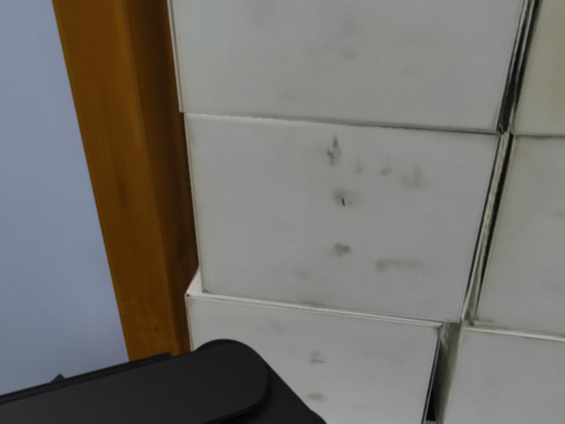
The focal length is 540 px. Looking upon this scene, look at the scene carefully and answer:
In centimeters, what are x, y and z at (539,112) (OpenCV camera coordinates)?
(21.3, -8.2, 45.1)

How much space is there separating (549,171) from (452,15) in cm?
16.3

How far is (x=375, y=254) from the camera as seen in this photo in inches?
21.57

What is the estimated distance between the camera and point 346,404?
2.160ft

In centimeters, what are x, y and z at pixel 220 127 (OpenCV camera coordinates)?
(-5.8, -7.9, 50.9)

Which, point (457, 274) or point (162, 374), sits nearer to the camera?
point (162, 374)

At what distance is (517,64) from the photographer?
43.5 cm

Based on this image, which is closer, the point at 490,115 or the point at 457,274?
the point at 490,115

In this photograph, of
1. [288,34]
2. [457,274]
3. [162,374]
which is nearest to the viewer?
[162,374]

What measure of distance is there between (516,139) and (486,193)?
2.16 inches

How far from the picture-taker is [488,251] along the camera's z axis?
530 millimetres

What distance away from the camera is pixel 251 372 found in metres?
0.323

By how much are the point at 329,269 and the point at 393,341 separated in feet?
0.373

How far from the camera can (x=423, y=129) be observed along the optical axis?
474 mm

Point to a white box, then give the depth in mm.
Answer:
(315, 181), 519 mm

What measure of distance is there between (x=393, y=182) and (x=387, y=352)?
21.1 cm

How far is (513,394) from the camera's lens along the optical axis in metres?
0.597

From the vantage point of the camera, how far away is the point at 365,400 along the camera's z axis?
649mm
